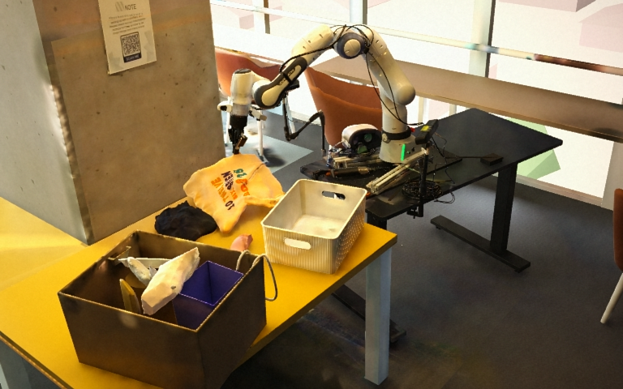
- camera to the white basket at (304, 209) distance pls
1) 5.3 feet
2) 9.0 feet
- 2
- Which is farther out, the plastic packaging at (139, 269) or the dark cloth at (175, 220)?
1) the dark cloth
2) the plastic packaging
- 1
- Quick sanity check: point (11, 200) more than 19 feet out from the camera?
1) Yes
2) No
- 2
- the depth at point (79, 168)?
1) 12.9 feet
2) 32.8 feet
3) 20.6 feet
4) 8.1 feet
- 4
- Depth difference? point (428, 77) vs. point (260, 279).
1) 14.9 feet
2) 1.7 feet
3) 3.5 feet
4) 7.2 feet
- 4
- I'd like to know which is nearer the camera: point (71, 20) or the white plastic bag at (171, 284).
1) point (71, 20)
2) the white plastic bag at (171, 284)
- 2
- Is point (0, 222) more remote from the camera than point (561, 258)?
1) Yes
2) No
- 2
